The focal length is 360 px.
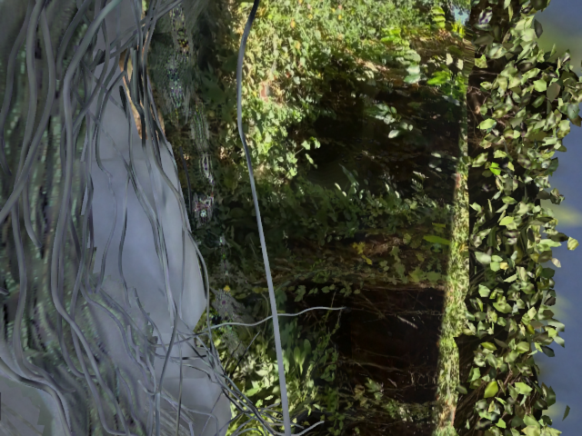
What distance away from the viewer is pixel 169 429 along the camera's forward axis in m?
0.420

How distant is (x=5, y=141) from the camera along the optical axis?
0.190 m

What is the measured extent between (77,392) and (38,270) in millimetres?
112

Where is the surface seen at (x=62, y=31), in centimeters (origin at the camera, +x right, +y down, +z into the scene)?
(-12.7, -10.4, 20.0)

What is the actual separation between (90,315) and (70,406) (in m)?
0.072

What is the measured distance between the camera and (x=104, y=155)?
0.290m

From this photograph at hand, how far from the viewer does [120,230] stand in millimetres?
324

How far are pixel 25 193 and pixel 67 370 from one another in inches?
5.41

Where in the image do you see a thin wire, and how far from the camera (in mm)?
(275, 322), 195 mm

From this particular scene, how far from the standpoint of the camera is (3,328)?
0.203m

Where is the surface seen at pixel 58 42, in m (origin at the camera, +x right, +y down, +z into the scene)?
(-0.129, -0.098, 0.200)

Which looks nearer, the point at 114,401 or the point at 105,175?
the point at 114,401

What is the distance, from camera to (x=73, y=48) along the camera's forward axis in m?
0.209

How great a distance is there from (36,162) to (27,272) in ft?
0.214

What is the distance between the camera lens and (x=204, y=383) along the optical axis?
0.442 metres

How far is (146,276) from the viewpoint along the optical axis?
35.2 cm

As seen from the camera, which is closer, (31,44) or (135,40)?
(31,44)
